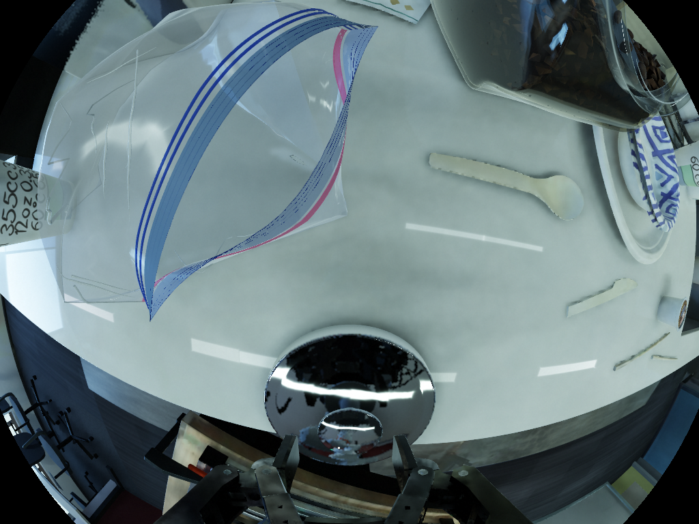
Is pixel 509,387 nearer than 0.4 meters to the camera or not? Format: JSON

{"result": true}

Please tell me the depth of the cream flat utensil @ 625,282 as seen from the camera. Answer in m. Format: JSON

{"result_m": 0.172}

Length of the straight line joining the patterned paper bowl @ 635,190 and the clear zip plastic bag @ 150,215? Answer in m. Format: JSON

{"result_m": 0.388}

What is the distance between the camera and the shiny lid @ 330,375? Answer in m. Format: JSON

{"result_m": 0.161}

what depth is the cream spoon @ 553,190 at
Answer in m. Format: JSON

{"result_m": 0.161}

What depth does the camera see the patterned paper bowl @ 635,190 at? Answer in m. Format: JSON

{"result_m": 0.144}

